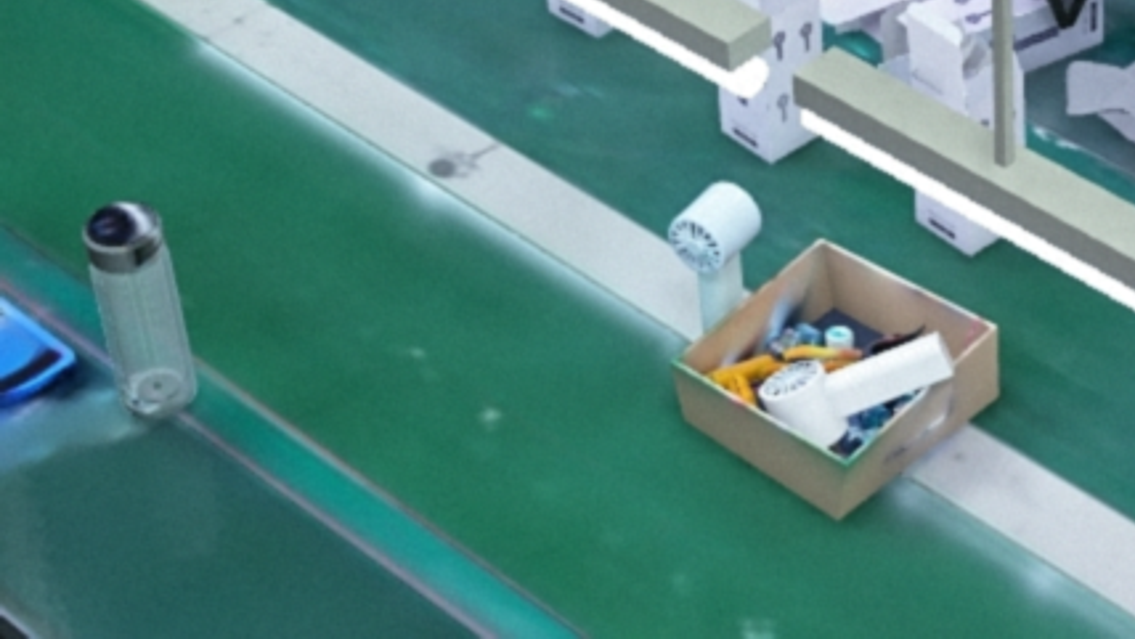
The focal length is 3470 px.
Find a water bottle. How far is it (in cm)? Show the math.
Position in the image: (141, 356)
Edge pixels: (100, 319), (179, 301)
Size in pixels = sqrt((179 - 100)^2 + (319 - 301)^2) = 81 px
True size ≈ 6.6 cm
Distance = focal length * true size / size in pixels = 3470 * 6.6 / 81 = 282.7 cm
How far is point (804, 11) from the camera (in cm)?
312.4
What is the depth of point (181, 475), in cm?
286.8
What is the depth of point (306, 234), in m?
3.127
